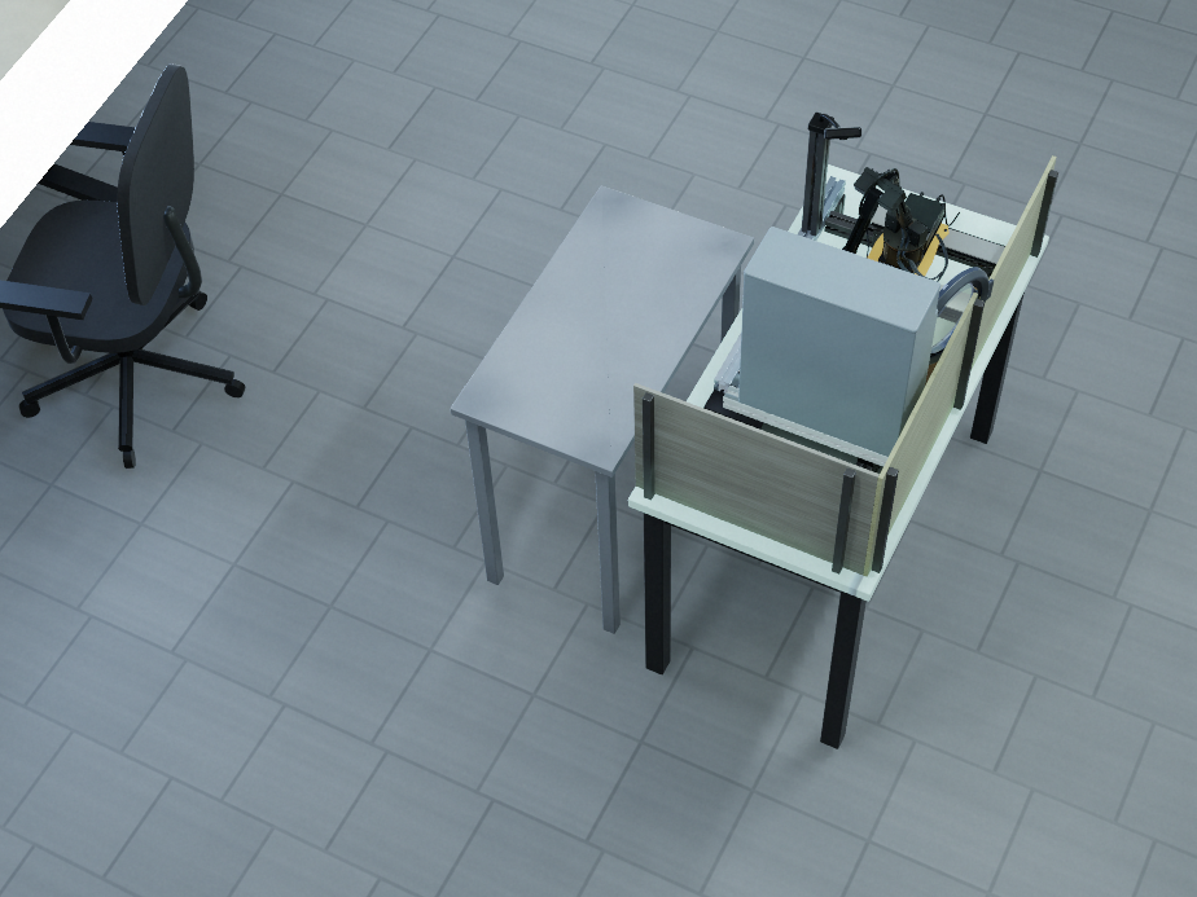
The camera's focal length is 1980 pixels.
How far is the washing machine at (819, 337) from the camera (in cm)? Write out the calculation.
True size ≈ 41.9 cm
Endpoints: (742, 311), (927, 374)
Size in pixels = sqrt((927 - 742)^2 + (374 - 311)^2) = 195 px
Distance = focal length * true size / size in pixels = 1980 * 41.9 / 195 = 425.4 cm
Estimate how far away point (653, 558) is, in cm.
463.3
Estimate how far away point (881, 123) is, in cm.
614.6
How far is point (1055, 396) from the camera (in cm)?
550.6
